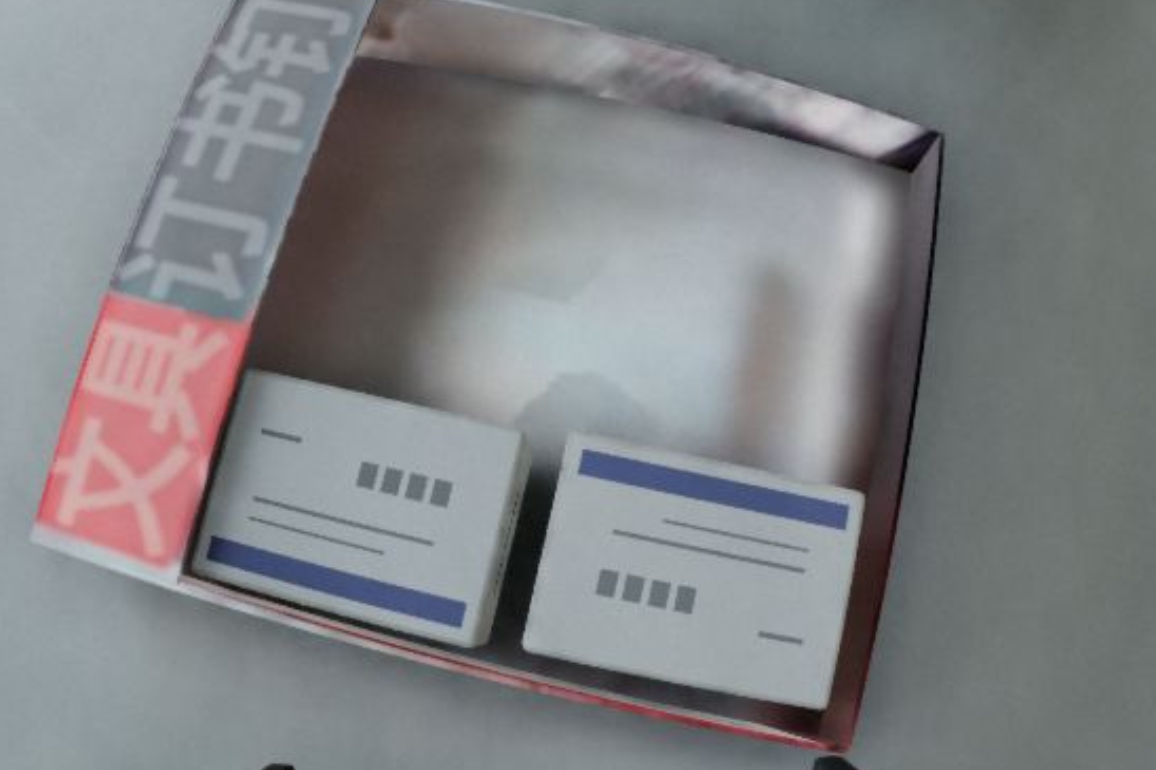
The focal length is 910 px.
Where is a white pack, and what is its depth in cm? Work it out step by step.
Pixel: (644, 566)
Opposite edges: (545, 540), (847, 604)
Size in the image = √((847 - 545)² + (604 - 540)²) = 309 px
Real size ≈ 5.4 cm
Depth = focal length × real size / size in the image = 910 × 5.4 / 309 = 15.9 cm
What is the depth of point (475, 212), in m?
0.193
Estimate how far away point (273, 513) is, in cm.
15.5
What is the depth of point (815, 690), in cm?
14.8
